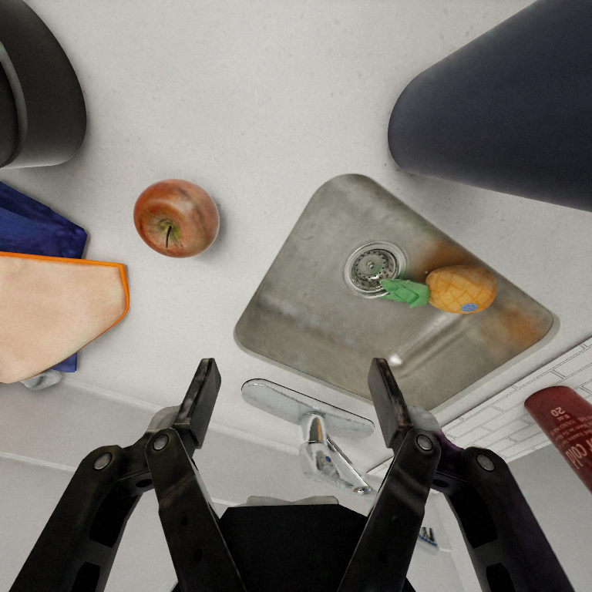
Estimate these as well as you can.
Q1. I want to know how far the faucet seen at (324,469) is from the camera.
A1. Depth: 30.8 centimeters.

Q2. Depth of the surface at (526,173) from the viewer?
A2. Close to 8.4 centimeters.

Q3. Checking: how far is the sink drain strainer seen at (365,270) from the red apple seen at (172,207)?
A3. Around 36.9 centimeters, point to point.

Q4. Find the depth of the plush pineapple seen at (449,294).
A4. Around 37.6 centimeters.

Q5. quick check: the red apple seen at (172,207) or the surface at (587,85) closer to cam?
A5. Looks like the surface at (587,85).

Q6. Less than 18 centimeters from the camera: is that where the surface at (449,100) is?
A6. yep

